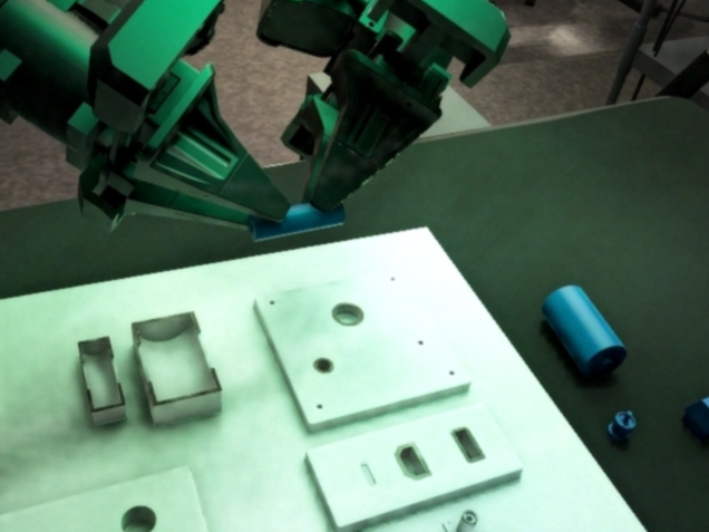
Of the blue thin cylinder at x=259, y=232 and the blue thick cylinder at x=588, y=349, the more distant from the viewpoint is the blue thick cylinder.
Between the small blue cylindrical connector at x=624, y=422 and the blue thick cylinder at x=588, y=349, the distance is 5.2 cm.
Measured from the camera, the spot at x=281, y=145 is 207.2 cm away.
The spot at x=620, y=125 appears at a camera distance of 78.9 cm.
